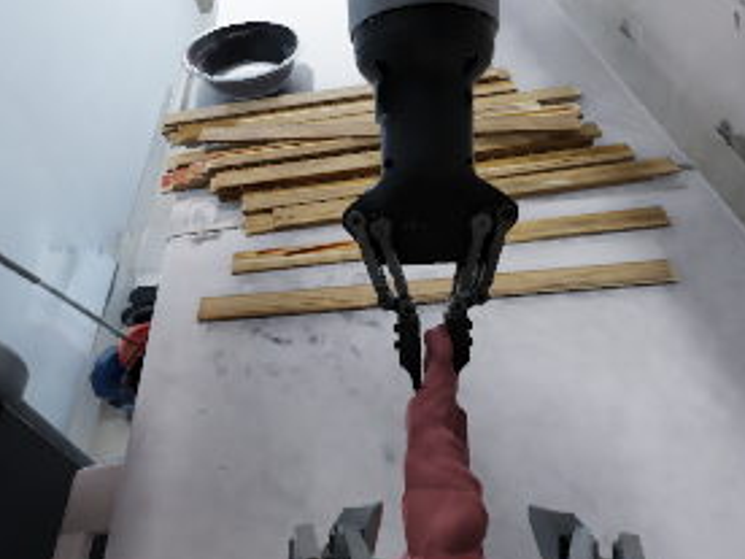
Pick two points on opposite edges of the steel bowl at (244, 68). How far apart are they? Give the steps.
Real span: about 17.9 cm
Opposite edges: (180, 59), (293, 59)
Span in pixels = 293 - 180 = 113 px
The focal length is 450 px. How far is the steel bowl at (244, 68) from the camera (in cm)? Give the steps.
Depth = focal length * real span / span in pixels = 450 * 17.9 / 113 = 71.3 cm
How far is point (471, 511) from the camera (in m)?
0.218
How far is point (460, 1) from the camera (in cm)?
19.0
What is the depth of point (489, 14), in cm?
20.2
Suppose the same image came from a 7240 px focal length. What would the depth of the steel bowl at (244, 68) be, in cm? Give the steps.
Depth = focal length * real span / span in pixels = 7240 * 17.9 / 113 = 1146.9 cm
